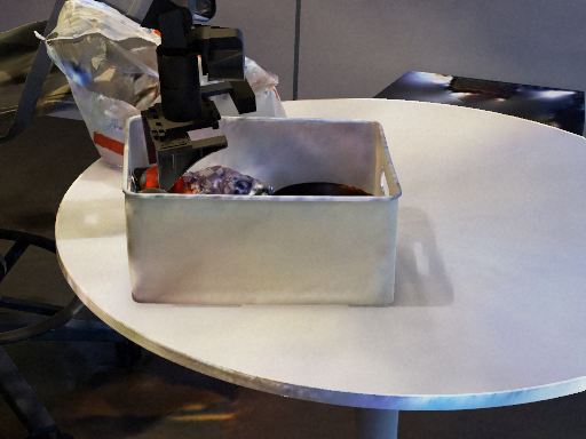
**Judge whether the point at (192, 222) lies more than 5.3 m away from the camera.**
No.

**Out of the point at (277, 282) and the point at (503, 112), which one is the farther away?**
The point at (503, 112).

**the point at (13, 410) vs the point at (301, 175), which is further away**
The point at (13, 410).

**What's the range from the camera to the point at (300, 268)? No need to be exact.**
2.6 m.

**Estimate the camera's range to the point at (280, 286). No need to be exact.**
2.6 m.

